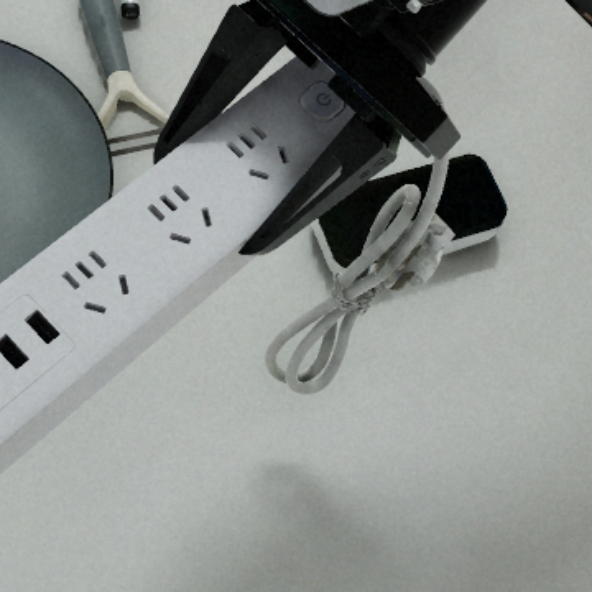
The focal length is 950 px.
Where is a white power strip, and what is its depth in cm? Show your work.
Location: (120, 277)
Edge pixels: (89, 215), (176, 323)
Apparent span = sqrt((176 - 89)^2 + (323 - 215)^2) = 139 px
True span ≈ 5.4 cm
Depth = focal length * true span / apparent span = 950 * 5.4 / 139 = 36.9 cm
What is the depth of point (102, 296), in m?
0.35
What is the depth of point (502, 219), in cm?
63.5
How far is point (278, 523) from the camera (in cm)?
56.7
